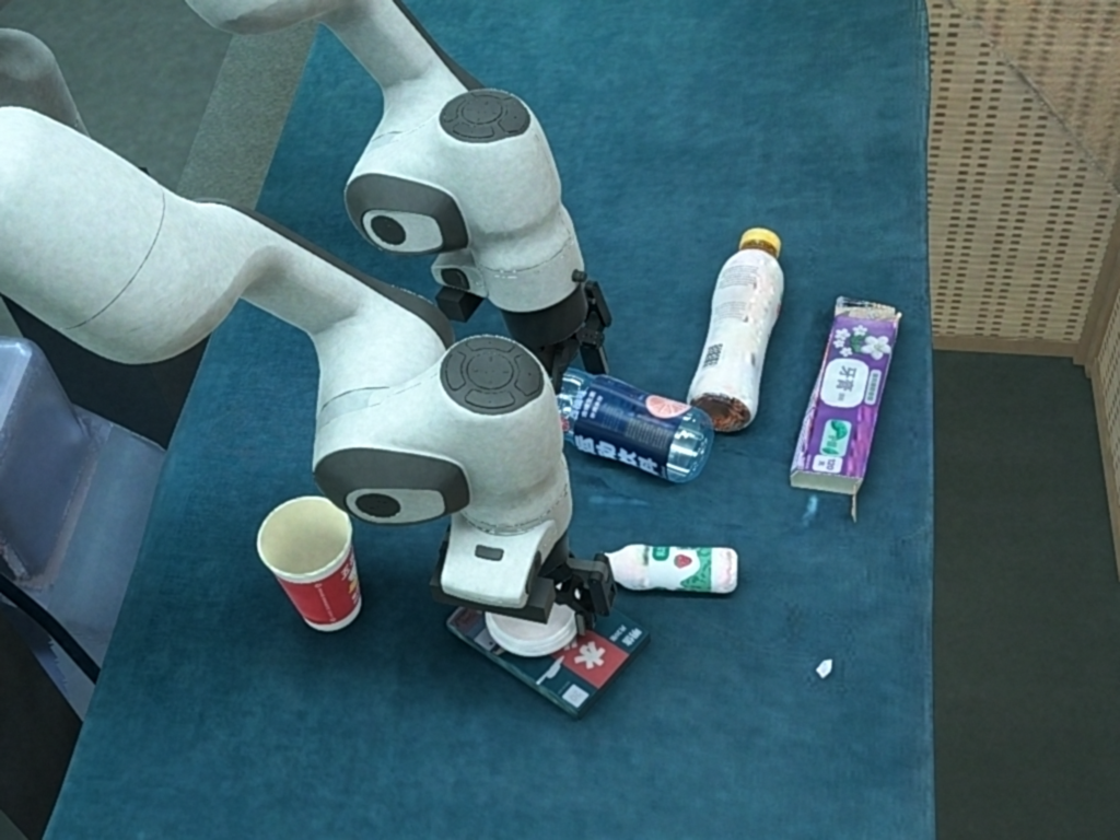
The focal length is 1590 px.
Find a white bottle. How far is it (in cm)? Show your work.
Position in the image: (742, 350)
Opposite edges: (709, 327), (767, 342)
Size in pixels = sqrt((767 - 709)^2 + (342 - 327)^2) = 60 px
Real size ≈ 5.6 cm
Depth = focal length * real size / size in pixels = 1590 * 5.6 / 60 = 148.4 cm
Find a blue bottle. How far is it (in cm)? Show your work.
Position in the image: (590, 416)
Opposite edges: (620, 460), (644, 391)
Size in pixels = sqrt((644 - 620)^2 + (460 - 391)^2) = 73 px
Real size ≈ 6.6 cm
Depth = focal length * real size / size in pixels = 1590 * 6.6 / 73 = 143.8 cm
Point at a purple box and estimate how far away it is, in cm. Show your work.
Position in the image: (825, 451)
Opposite edges: (810, 400), (876, 415)
Size in pixels = sqrt((876 - 810)^2 + (415 - 400)^2) = 68 px
Real size ≈ 6.3 cm
Depth = focal length * real size / size in pixels = 1590 * 6.3 / 68 = 147.3 cm
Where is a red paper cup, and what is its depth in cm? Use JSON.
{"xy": [314, 566], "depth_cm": 140.9}
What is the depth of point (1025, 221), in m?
2.182
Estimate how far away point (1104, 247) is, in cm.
220.1
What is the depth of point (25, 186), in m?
0.895
